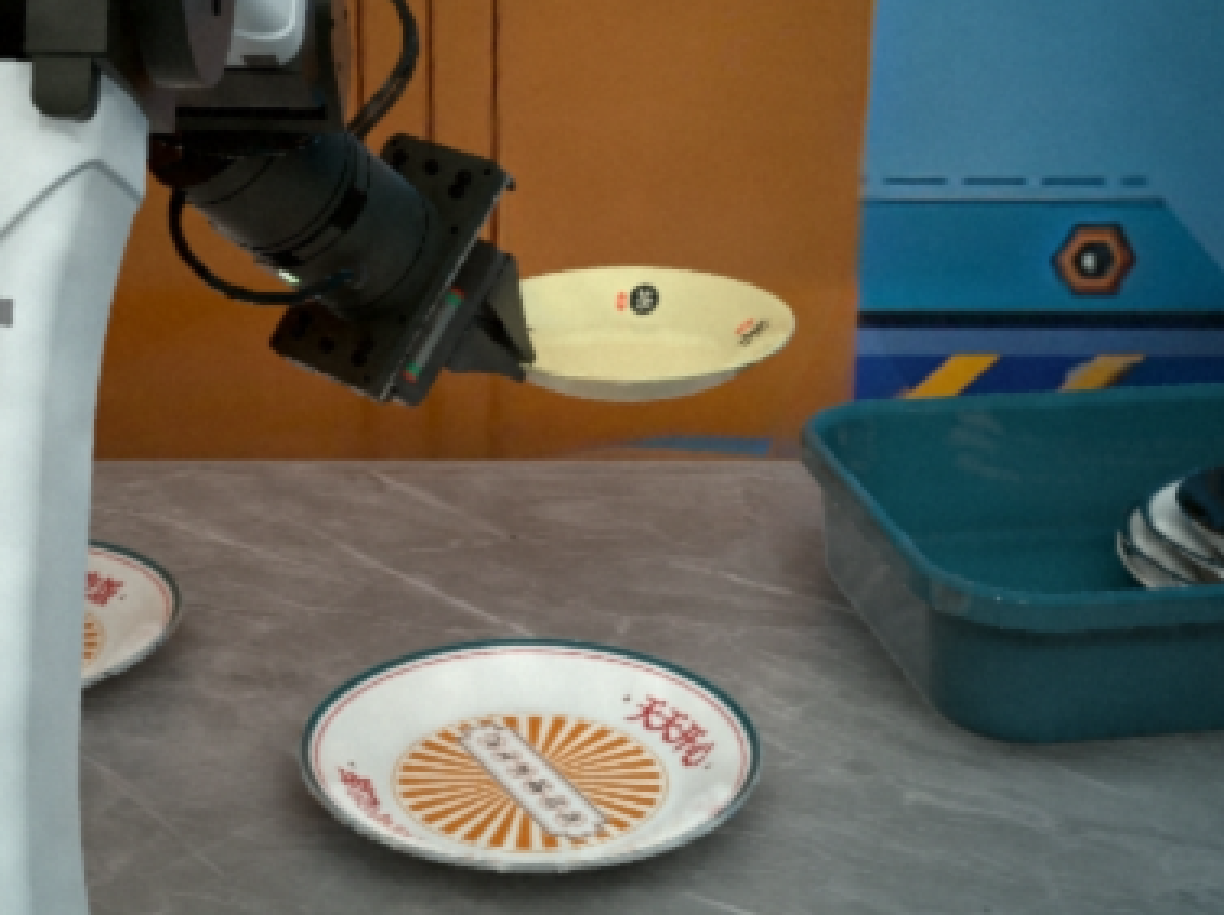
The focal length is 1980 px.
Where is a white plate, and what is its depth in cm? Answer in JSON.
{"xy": [436, 767], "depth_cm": 77.1}
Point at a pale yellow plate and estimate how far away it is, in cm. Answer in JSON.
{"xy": [663, 313], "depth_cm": 92.8}
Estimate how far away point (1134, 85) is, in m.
1.08
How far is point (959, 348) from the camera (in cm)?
113.0
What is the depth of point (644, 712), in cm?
80.6
